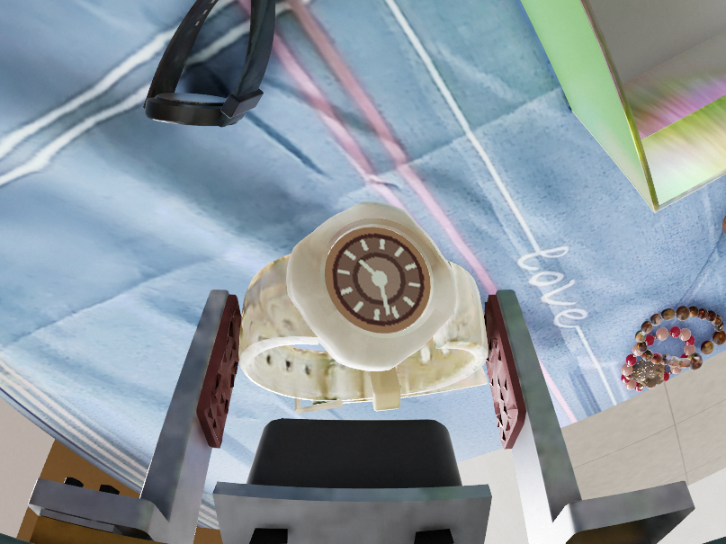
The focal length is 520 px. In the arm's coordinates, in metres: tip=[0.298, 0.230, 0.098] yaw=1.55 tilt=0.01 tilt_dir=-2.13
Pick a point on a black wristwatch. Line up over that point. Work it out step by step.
Black wristwatch: at (262, 40)
Spot straight below the gripper: (365, 156)
Offset right in the picture ≈ -0.037 m
Offset up in the picture ≈ 0.056 m
Picture right, in the arm's axes = (cos(yaw), sin(yaw)) = (cos(1.55), sin(1.55)) = (0.021, 1.000)
Picture up, in the arm's axes = (-sin(yaw), cos(yaw)) = (-1.000, 0.021)
Move = offset right · picture right + offset up · picture up = -0.037 · (0.021, 1.000) + 0.056 · (-1.000, 0.021) = (-0.057, -0.036) m
Target = tip + move = (0.298, 0.230) + (-0.057, -0.036) = (0.241, 0.194) m
Distance to move = √((-0.057)² + (-0.036)²) = 0.067 m
Lined up before moving (within 0.02 m)? 0.067 ≥ 0.02, so no
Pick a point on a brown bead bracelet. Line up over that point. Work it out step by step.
Brown bead bracelet: at (718, 325)
Spot straight below the gripper: (365, 156)
Offset right in the picture ≈ 0.228 m
Offset up in the picture ≈ -0.113 m
Picture right, in the arm's axes = (cos(yaw), sin(yaw)) = (cos(1.55), sin(1.55)) = (0.021, 1.000)
Picture up, in the arm's axes = (-sin(yaw), cos(yaw)) = (-1.000, 0.021)
Move = offset right · picture right + offset up · picture up = 0.228 · (0.021, 1.000) + (-0.113) · (-1.000, 0.021) = (0.118, 0.226) m
Target = tip + move = (0.298, 0.230) + (0.118, 0.226) = (0.416, 0.456) m
Distance to move = √(0.118² + 0.226²) = 0.255 m
Lined up before moving (within 0.02 m)? 0.255 ≥ 0.02, so no
